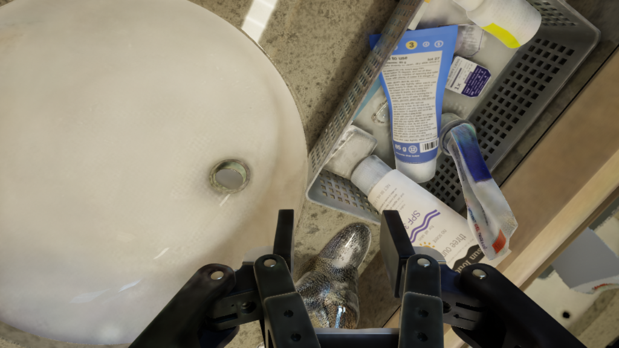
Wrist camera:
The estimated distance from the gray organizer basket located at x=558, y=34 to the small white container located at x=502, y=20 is 7.8 cm.
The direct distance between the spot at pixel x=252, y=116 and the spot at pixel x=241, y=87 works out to 4.1 cm.
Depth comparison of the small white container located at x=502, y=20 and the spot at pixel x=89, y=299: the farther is the spot at pixel x=89, y=299.
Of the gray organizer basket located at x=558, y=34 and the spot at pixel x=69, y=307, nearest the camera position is the gray organizer basket located at x=558, y=34.
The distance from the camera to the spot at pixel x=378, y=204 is 36.8 cm.
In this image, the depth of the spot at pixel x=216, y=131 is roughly 50.8 cm.
